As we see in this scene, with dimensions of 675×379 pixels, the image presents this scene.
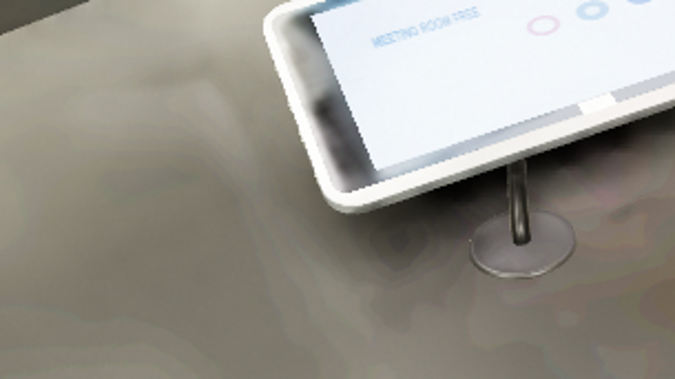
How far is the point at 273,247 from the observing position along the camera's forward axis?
464 mm

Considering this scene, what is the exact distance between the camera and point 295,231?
0.471m

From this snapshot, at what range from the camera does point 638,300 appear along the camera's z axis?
0.354 metres

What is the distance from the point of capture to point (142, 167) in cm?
58.0

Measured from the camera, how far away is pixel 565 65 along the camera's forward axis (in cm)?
45.4

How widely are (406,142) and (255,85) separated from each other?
0.231 meters

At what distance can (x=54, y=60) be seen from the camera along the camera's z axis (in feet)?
2.580

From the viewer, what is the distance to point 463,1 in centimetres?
49.4

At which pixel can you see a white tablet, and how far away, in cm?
(465,21), 48.4 cm

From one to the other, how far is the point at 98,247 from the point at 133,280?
0.163 ft

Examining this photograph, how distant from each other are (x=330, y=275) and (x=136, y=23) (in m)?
0.471

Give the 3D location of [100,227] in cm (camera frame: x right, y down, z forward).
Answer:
(-14.0, 2.4, 52.9)

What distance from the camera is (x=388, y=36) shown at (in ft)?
1.595

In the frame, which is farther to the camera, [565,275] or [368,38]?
[368,38]

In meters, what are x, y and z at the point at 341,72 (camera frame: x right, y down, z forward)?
(0.004, -0.065, 0.475)

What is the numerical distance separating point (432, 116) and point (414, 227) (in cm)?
6.0
